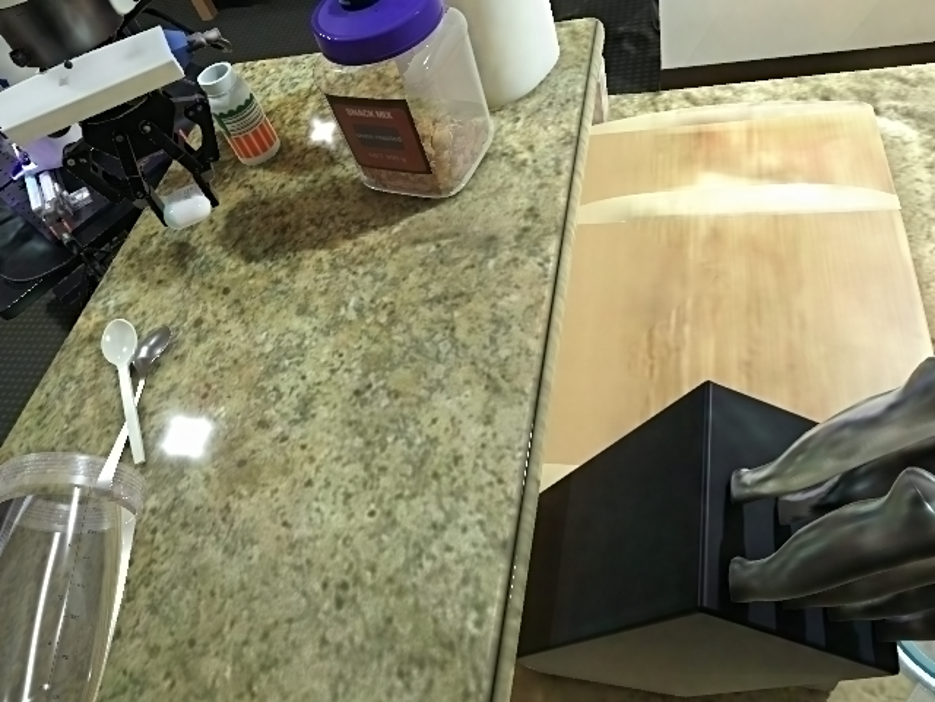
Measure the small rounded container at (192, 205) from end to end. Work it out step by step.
True span ≈ 4.4 cm
Edge pixels: (163, 216), (207, 197)
Apparent span = √((207 - 163)² + (216 - 197)²) = 48 px
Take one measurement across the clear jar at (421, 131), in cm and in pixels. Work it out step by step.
True span ≈ 14.0 cm
Edge pixels: (393, 58), (447, 197)
Apparent span = √((447 - 393)² + (197 - 58)²) = 149 px
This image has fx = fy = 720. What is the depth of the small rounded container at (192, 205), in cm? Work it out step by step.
Depth = focal length × true span / apparent span = 720 × 4.4 / 48 = 66.0 cm
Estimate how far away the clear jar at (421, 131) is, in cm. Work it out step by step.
Depth = focal length × true span / apparent span = 720 × 14.0 / 149 = 67.7 cm
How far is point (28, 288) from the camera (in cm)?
117.3
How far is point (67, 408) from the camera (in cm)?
66.4
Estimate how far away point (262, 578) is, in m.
0.515
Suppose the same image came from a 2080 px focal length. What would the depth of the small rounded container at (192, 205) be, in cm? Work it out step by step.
Depth = focal length × true span / apparent span = 2080 × 4.4 / 48 = 190.7 cm
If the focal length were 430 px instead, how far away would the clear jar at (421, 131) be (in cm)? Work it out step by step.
Depth = focal length × true span / apparent span = 430 × 14.0 / 149 = 40.4 cm
